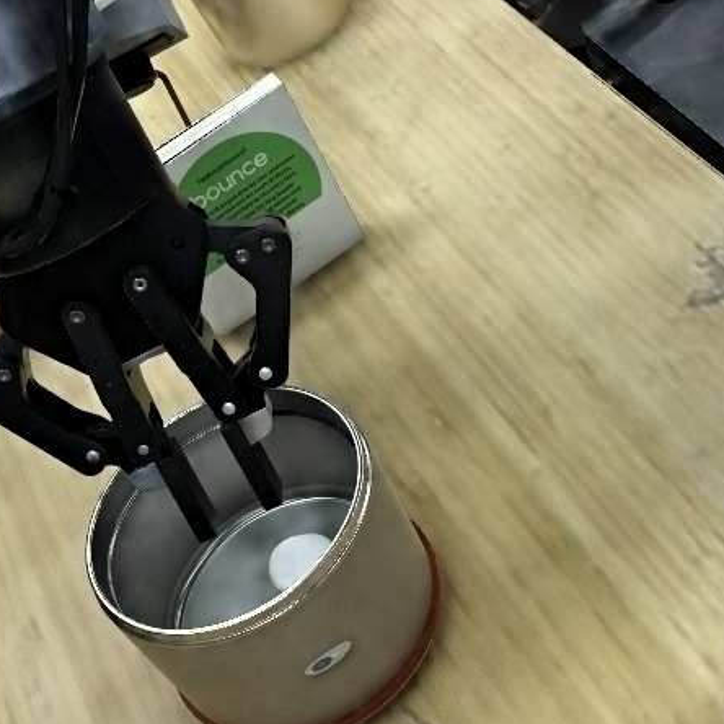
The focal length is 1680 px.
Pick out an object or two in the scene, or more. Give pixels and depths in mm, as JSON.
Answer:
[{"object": "metal pitcher", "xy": [295, 4], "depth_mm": 938}]

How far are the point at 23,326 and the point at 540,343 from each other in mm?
241

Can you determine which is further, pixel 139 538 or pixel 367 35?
pixel 367 35

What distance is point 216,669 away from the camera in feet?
1.956

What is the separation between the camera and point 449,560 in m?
0.672

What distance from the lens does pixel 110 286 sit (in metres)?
0.592

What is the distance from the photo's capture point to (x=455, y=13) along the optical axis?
3.033 ft

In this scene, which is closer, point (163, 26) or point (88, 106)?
point (88, 106)

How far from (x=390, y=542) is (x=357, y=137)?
32.8 centimetres

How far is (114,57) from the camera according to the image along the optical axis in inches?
25.26

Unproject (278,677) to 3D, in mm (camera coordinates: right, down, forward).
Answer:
(-30, 114, 601)

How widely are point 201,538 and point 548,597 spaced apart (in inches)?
5.28

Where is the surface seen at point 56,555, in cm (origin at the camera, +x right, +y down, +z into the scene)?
(-14.0, 8.9, 76.2)

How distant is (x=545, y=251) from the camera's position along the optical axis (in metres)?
0.770

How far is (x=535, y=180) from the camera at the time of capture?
80.6 cm

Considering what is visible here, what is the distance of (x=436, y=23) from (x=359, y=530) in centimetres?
41.6

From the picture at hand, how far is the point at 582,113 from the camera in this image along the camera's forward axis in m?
0.825

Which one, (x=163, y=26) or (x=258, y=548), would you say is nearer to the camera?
(x=163, y=26)
